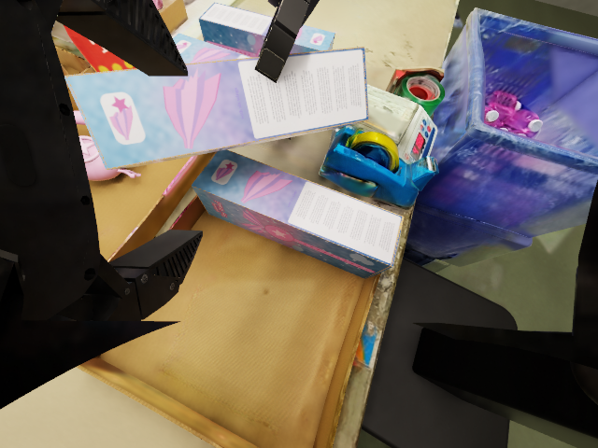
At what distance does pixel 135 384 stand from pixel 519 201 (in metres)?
0.87

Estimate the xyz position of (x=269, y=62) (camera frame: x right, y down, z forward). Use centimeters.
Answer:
(-3.3, -17.5, 24.1)

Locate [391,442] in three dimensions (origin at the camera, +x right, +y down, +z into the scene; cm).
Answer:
(26.2, 63.3, 66.0)

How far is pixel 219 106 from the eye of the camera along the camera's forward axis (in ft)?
0.80

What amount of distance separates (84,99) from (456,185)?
2.372 ft

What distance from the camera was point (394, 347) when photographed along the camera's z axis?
76.2cm

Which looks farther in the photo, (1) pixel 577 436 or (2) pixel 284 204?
(1) pixel 577 436

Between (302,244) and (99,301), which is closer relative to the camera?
(99,301)

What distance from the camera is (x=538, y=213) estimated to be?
0.61 m

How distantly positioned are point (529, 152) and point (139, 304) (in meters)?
0.66

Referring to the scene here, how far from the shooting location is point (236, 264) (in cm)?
39.4

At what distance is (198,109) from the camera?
237 mm

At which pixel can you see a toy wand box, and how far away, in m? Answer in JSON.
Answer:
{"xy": [114, 101], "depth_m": 0.211}

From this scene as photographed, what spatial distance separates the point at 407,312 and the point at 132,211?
2.869 feet

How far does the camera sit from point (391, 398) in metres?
0.70

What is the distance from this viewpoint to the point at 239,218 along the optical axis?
38.4 centimetres

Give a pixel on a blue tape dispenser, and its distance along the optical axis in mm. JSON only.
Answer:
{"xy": [347, 165], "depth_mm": 427}

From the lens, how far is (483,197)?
61.2cm

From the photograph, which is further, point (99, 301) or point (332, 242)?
point (332, 242)
